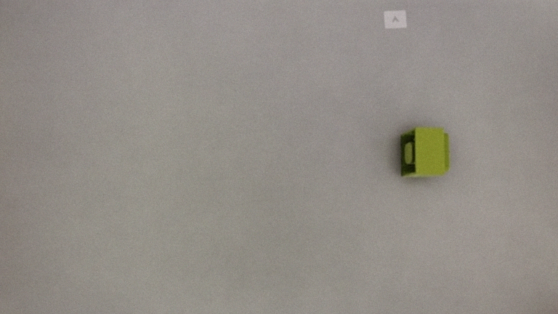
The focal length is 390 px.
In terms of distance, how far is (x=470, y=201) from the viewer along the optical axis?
0.29 m

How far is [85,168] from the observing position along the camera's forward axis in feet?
0.95

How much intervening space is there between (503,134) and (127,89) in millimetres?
287

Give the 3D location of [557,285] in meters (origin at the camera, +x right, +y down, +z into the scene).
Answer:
(0.203, 0.093, 0.283)

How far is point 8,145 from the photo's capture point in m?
0.29

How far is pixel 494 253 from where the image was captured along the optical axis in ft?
0.94

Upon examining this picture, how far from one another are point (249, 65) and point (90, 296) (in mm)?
207

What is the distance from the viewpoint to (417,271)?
28.4 centimetres

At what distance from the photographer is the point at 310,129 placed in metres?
0.29

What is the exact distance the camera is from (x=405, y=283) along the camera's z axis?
283 mm

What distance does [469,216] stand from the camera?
0.29 meters

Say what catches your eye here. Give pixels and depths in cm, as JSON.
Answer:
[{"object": "lime green toy brick", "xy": [418, 145], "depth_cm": 26.0}]

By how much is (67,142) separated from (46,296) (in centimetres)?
11.3

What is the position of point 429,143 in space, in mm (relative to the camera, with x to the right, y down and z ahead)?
(100, -9, 261)

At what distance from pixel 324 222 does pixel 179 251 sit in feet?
0.35
